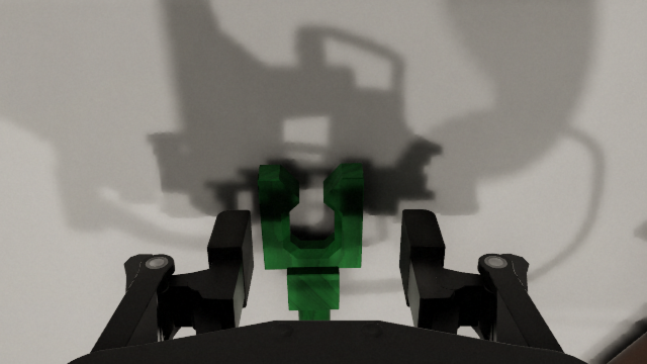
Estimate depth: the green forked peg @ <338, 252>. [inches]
6.7 in

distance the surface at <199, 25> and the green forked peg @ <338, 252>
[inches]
2.8 in

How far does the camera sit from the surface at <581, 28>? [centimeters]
14.8 cm

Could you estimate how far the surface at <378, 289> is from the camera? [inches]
7.6 in

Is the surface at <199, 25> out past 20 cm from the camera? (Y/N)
N

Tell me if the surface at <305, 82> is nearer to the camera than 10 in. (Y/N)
Y

